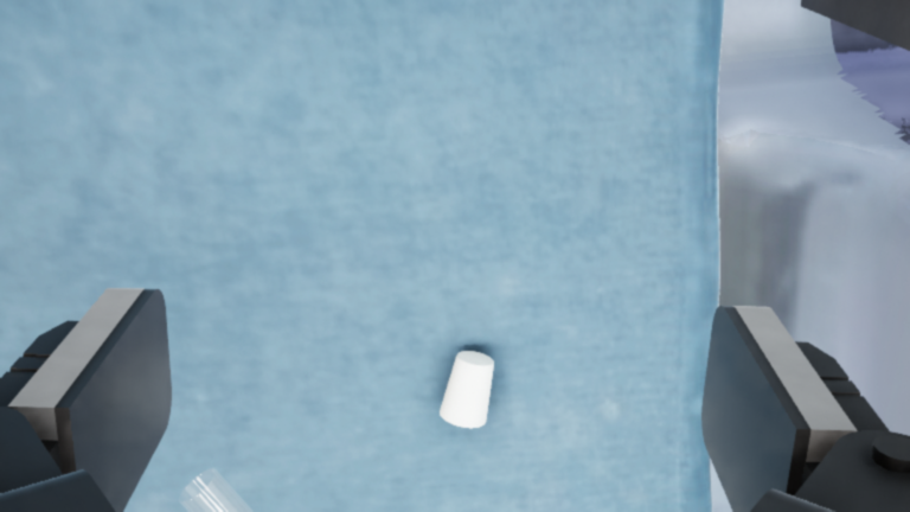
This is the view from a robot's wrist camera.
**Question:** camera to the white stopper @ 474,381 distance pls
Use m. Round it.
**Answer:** 0.42 m, roughly.

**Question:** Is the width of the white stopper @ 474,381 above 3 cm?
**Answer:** no

